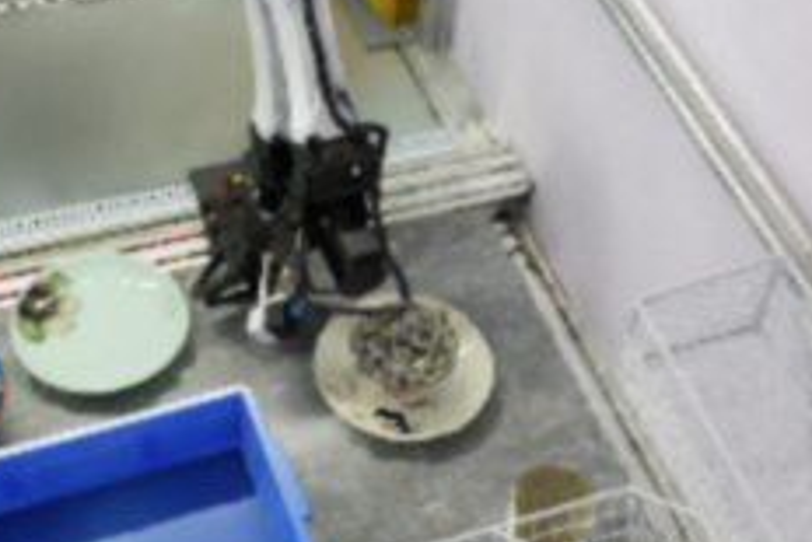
estimated depth of the light green plate at (x=120, y=312): 1.4 m
the light green plate at (x=120, y=312) width: 0.2 m
measured distance the light green plate at (x=120, y=312) to the white mesh basket at (x=631, y=372): 0.6 m
far object the leaf patterned bowl at (x=411, y=337) vs the white mesh basket at (x=631, y=372): the leaf patterned bowl
